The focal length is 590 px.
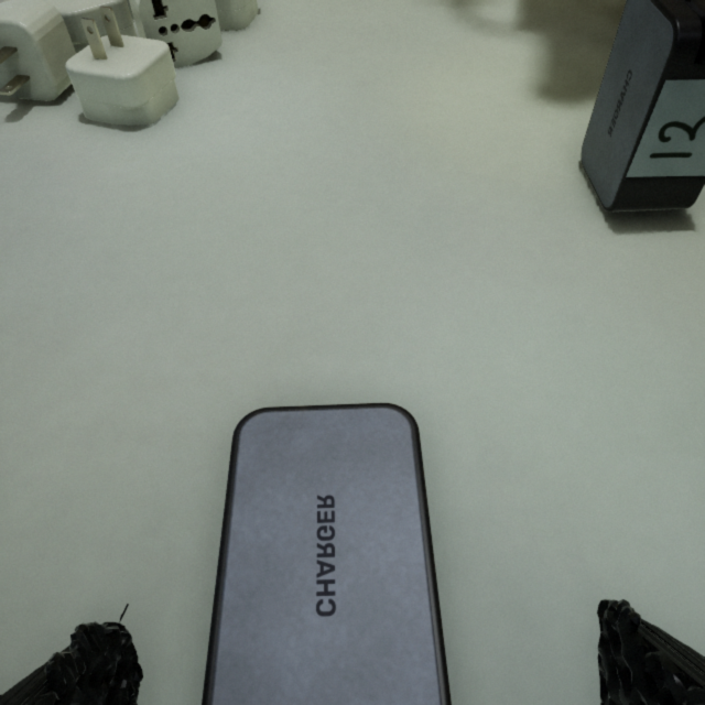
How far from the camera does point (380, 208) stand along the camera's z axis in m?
0.223

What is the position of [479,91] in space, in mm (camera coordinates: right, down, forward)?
(60, -122, 278)

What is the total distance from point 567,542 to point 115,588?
106mm

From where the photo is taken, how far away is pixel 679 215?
0.216m

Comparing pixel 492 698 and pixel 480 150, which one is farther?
pixel 480 150

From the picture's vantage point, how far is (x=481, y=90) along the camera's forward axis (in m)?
0.278

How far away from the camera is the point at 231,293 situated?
19.6 cm

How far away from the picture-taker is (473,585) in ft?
0.441

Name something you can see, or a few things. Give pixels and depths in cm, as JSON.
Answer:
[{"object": "white cube charger", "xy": [115, 69], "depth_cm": 24.8}]

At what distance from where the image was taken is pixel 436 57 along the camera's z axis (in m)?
0.301

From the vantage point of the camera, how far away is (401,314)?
0.188m

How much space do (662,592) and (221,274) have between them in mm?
156

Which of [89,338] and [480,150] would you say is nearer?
[89,338]

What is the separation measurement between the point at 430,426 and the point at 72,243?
14.6 centimetres

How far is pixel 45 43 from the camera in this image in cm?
26.3

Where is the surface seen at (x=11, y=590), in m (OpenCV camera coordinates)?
(-0.078, 0.055, 0.136)

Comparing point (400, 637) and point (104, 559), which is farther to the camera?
point (104, 559)

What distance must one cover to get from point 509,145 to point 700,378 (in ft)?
0.417
